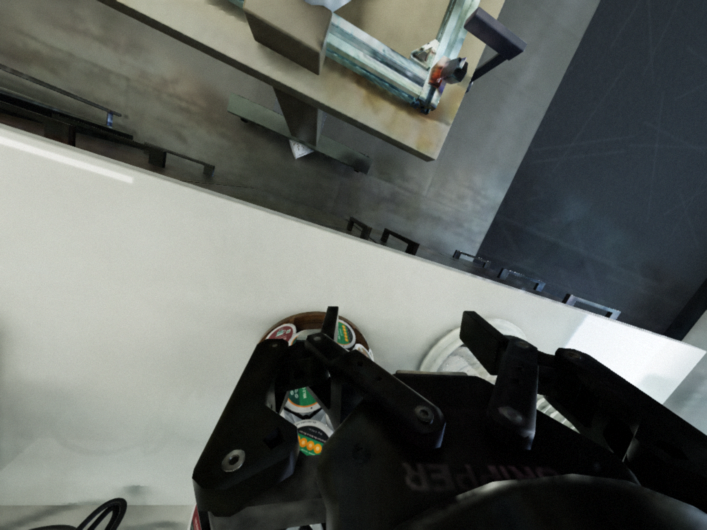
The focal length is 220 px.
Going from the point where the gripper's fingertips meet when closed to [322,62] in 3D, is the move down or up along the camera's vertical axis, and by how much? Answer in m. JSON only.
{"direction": "up", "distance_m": 0.373}

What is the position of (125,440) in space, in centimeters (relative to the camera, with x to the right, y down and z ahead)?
(-37.9, 29.2, 37.0)

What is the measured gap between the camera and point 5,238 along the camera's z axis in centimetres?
26.1

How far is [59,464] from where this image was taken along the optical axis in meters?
0.363

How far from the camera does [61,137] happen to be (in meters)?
0.327

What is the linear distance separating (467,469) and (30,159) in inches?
18.04

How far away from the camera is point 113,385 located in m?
0.338

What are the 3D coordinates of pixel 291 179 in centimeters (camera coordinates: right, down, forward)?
(-30.3, -41.7, 107.8)

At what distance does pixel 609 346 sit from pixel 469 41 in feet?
2.320

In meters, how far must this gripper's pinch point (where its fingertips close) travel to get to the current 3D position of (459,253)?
1.019

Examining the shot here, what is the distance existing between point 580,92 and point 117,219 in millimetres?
1960

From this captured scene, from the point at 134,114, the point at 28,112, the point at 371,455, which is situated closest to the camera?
the point at 371,455

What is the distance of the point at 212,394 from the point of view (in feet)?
1.217

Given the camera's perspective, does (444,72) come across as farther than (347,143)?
No

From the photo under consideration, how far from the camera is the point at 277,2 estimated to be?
11.78 inches

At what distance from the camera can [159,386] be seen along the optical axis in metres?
0.351

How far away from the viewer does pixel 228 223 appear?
0.297 meters

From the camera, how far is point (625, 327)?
0.496 meters

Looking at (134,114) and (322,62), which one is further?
(134,114)

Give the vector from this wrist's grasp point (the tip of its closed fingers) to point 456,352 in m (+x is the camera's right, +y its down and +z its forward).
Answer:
(0.153, 0.122, 0.235)

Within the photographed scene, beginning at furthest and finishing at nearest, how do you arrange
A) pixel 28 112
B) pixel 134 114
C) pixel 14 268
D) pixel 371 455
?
pixel 134 114, pixel 28 112, pixel 14 268, pixel 371 455

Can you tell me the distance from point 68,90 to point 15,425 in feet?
3.963

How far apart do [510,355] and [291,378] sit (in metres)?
0.094

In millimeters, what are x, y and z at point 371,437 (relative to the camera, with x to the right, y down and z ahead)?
(5, 49, 63)

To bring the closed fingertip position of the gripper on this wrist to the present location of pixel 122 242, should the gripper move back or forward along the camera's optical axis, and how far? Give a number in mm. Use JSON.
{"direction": "forward", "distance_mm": 117}

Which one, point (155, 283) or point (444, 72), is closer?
point (155, 283)

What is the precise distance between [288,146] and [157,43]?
574 millimetres
